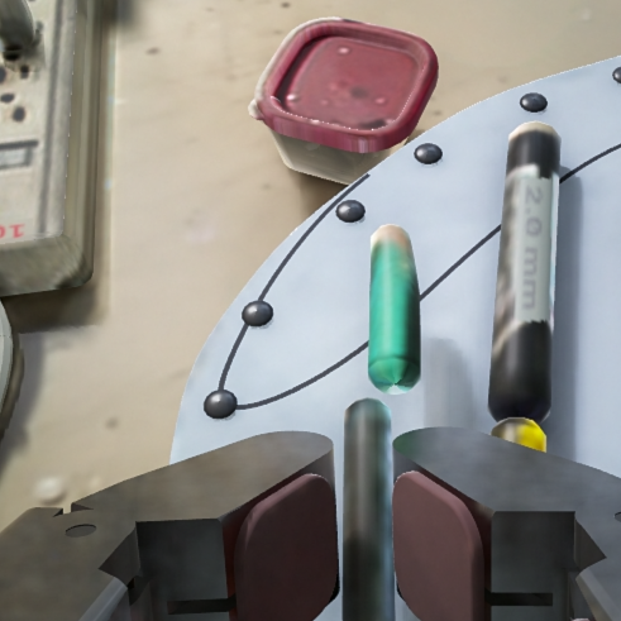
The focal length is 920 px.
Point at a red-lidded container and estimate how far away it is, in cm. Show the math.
Pixel: (358, 91)
Edges: (268, 64), (427, 103)
Span in pixels = sqrt((427 - 268)^2 + (103 - 64)^2) = 164 px
Actual span ≈ 7.5 cm
Distance from the camera = focal length * actual span / span in pixels = 920 * 7.5 / 164 = 42.1 cm
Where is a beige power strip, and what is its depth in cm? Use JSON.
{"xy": [12, 184], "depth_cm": 39.9}
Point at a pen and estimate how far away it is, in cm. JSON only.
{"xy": [369, 495], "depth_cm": 20.7}
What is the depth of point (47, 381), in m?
0.379
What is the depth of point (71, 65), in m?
0.439
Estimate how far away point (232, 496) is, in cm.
16.5
